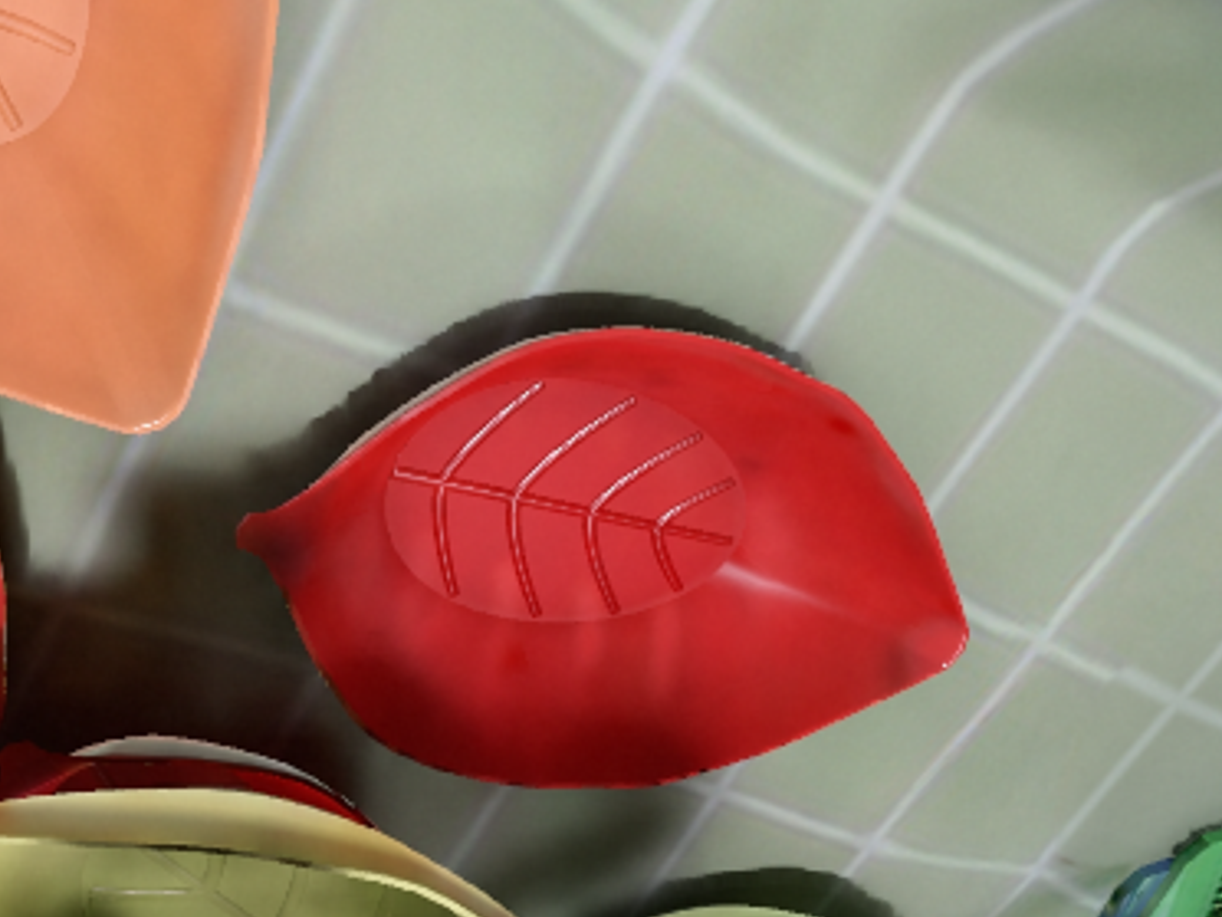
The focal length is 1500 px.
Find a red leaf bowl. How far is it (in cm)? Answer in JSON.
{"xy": [520, 612], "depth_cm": 23.2}
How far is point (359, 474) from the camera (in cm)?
19.8
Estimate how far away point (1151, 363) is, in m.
0.241
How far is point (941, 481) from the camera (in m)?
0.244
